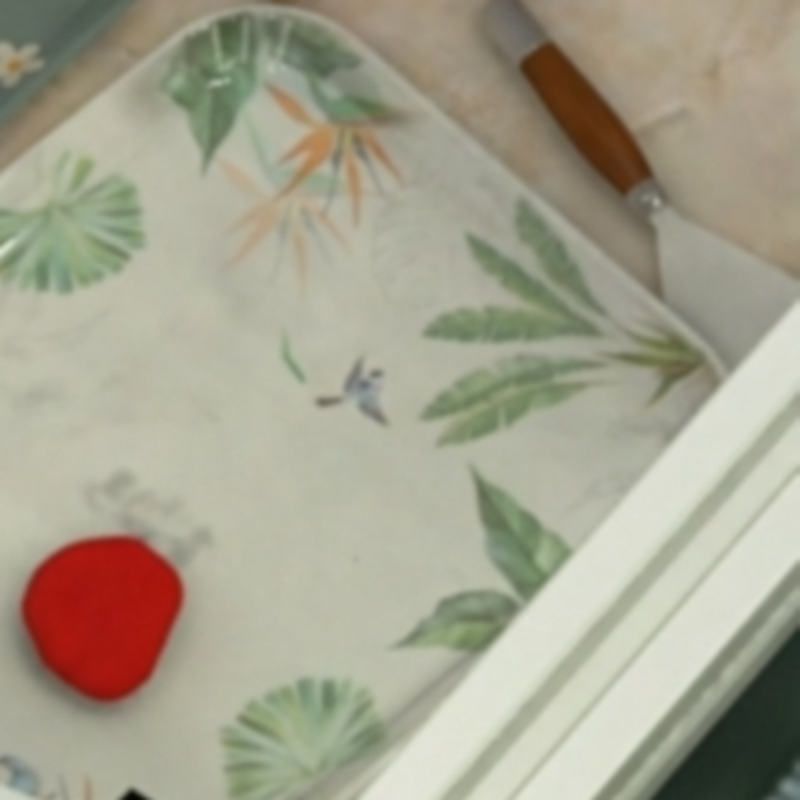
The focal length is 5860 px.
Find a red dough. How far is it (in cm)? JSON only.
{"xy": [95, 645], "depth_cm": 235.1}
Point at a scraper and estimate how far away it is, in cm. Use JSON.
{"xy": [727, 291], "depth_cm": 244.2}
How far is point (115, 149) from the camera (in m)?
2.487
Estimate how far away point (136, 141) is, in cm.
249.1
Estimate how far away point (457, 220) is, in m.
2.466
